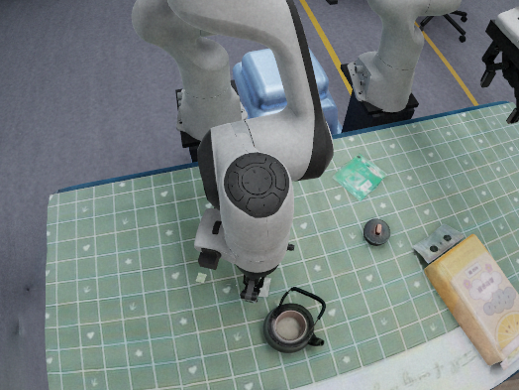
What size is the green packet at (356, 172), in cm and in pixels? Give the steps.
Real size: about 9.5 cm
Edges: (345, 163), (375, 189)
Size in the image = sqrt((375 - 345)^2 + (189 - 163)^2) = 40 px
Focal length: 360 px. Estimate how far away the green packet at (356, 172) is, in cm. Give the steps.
Depth = focal length * real size / size in the image = 360 * 9.5 / 40 = 85.5 cm
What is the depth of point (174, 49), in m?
0.672
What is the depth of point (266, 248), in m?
0.418
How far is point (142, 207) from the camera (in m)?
0.801
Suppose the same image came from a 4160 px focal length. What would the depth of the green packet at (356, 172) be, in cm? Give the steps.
Depth = focal length * real size / size in the image = 4160 * 9.5 / 40 = 988.0 cm
